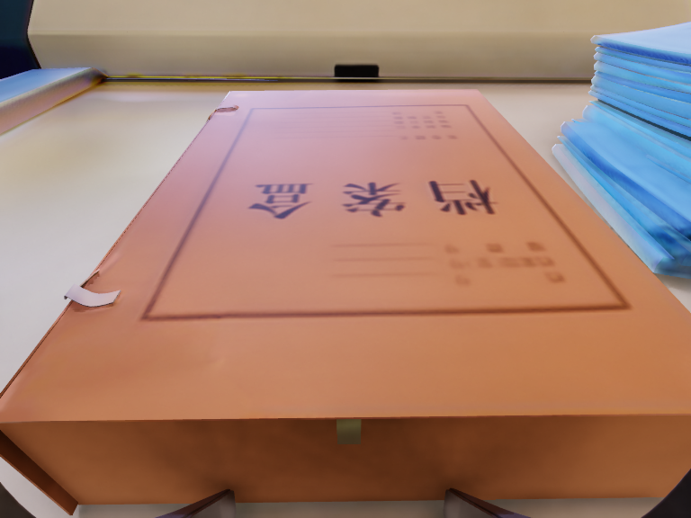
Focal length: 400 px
Compared to the brown cardboard file box seen at (407, 327), how much farther from the lens is the spot at pixel (301, 24), in cm?
46.8 cm
depth from camera for the blue paper sheet seen at (664, 138)
I need it in cm.
31.5 cm
If I'm looking through this camera, how far away is the spot at pixel (133, 49), in cm?
61.1 cm
How far is the brown cardboard file box seen at (407, 327) to the spot at pixel (133, 49), in cm?
68.4 cm
Distance of the spot at pixel (647, 96) from the lens, in cm?
33.0 cm
What's the z-distance of the spot at pixel (223, 153) from the camera, in cm?
24.4 cm
Would you say the spot at pixel (15, 11) sits under 200 cm away from the camera? (Y/N)
Y
